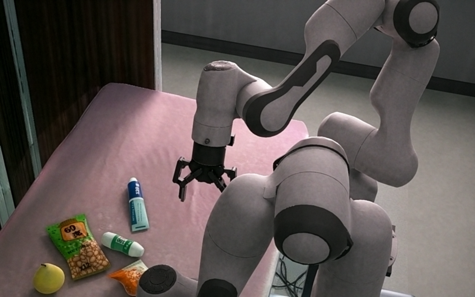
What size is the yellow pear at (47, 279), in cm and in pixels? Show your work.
Actual span ≈ 7.0 cm
Edge pixels: (42, 292), (55, 265)
Span in the image = √((55 - 42)² + (292 - 265)²) = 30 px
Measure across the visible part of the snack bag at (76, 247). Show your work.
Actual span ≈ 8.8 cm
Edge pixels: (63, 254), (94, 239)
Span in the image = √((94 - 63)² + (254 - 239)²) = 34 px
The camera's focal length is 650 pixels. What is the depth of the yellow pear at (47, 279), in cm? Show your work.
Depth = focal length × actual span / span in the image = 650 × 7.0 / 30 = 151.7 cm
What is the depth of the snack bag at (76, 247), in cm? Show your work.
Depth = focal length × actual span / span in the image = 650 × 8.8 / 34 = 168.2 cm
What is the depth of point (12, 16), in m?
2.114
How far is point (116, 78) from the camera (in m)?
2.382
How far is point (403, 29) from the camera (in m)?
1.395
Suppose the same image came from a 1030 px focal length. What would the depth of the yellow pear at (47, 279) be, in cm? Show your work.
Depth = focal length × actual span / span in the image = 1030 × 7.0 / 30 = 240.3 cm
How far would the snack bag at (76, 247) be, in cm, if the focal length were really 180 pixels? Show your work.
Depth = focal length × actual span / span in the image = 180 × 8.8 / 34 = 46.6 cm
